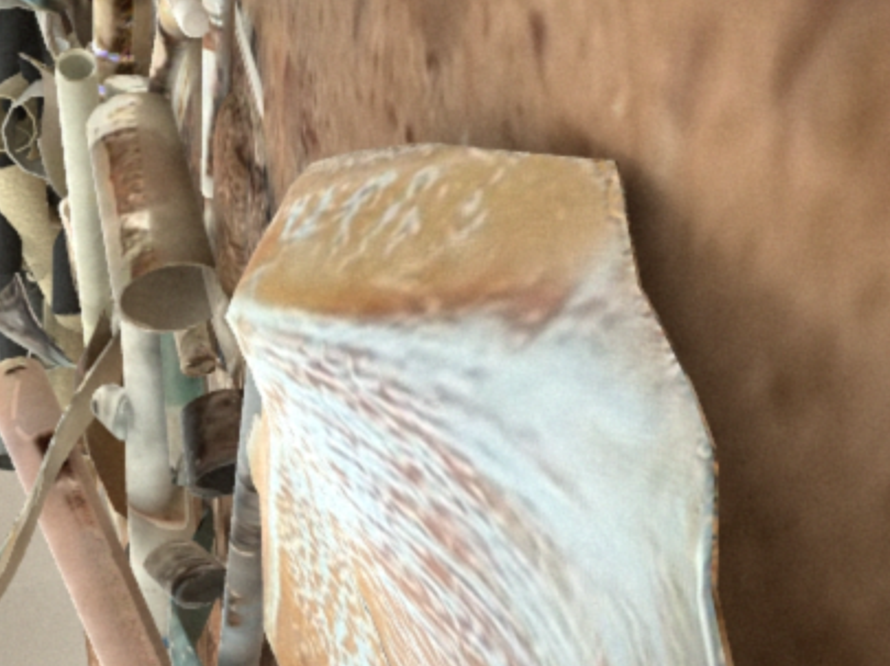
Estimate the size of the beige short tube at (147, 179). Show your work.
Real size ≈ 13.3 cm
Endpoints: (133, 92), (173, 331)
Size in pixels = √((173 − 133)² + (331 − 92)²) = 242 px
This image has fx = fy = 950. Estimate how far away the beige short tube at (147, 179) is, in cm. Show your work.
Depth = focal length × real size ÷ size in pixels = 950 × 13.3 ÷ 242 = 52.2 cm
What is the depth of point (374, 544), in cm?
20.4
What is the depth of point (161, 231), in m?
0.456
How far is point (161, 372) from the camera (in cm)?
57.3
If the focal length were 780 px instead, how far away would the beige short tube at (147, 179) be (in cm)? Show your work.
Depth = focal length × real size ÷ size in pixels = 780 × 13.3 ÷ 242 = 42.9 cm
